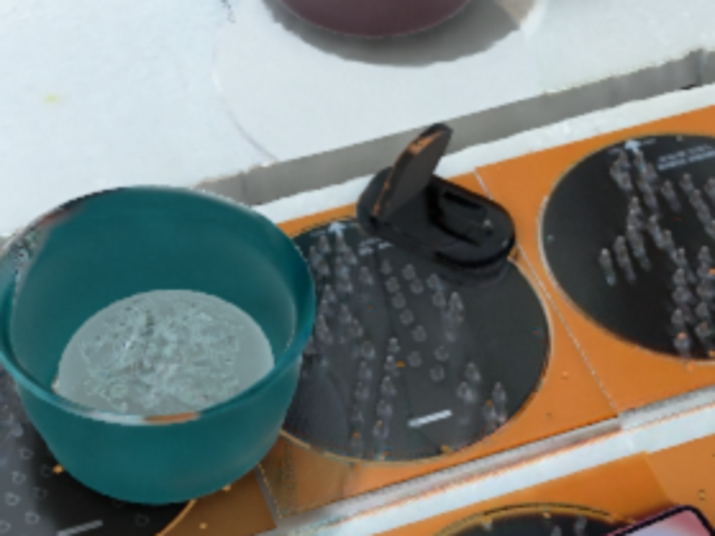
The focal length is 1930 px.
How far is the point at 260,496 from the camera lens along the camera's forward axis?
1055 millimetres

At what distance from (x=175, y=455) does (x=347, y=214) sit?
253 millimetres

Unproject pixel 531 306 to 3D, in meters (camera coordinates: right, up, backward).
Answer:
(0.103, -0.023, -1.147)

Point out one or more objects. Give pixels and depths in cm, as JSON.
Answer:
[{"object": "teal bowl", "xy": [70, 257], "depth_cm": 108.7}]

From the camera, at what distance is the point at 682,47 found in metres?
1.336

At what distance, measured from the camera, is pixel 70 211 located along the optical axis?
42.12 inches

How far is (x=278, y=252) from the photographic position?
3.483 ft

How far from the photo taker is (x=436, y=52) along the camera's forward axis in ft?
4.369

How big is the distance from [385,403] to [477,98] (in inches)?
11.55

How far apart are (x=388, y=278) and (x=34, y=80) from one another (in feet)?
1.022

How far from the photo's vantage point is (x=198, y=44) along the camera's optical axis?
133.6cm

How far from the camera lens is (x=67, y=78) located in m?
1.312

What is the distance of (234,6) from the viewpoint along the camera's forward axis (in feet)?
4.474

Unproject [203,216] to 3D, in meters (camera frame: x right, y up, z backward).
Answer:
(-0.087, 0.029, -1.085)
